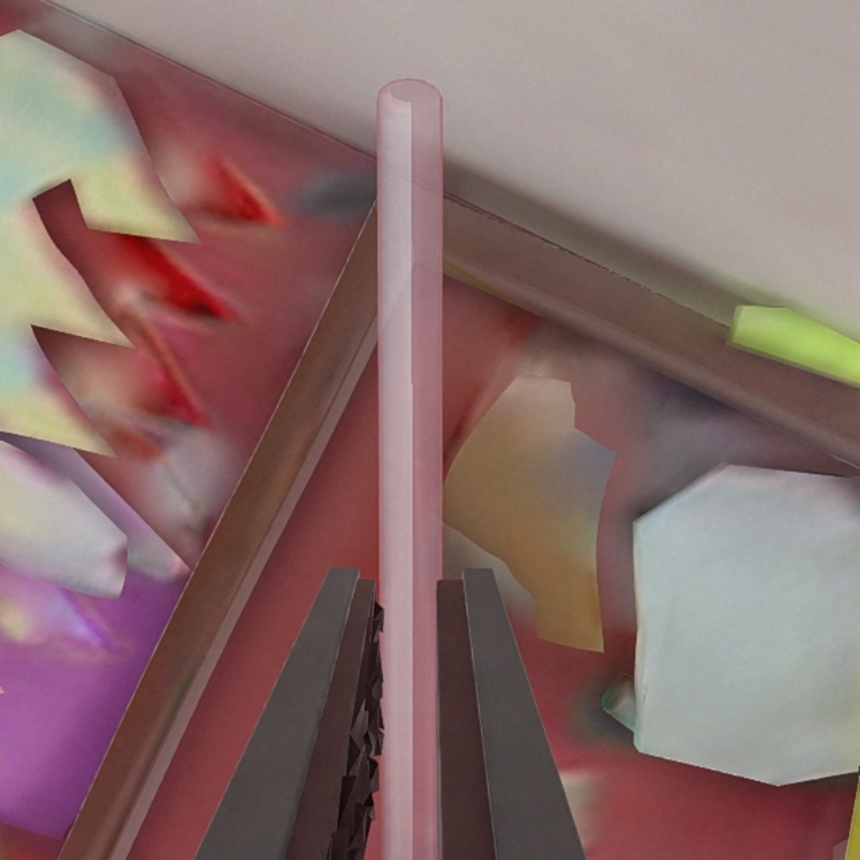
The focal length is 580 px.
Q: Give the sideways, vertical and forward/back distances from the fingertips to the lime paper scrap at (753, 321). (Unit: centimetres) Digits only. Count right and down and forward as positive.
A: [7.0, -3.6, 6.2]
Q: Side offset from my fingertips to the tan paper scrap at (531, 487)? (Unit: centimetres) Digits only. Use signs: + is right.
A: 2.8
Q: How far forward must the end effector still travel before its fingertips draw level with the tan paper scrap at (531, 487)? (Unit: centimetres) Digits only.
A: 7.8
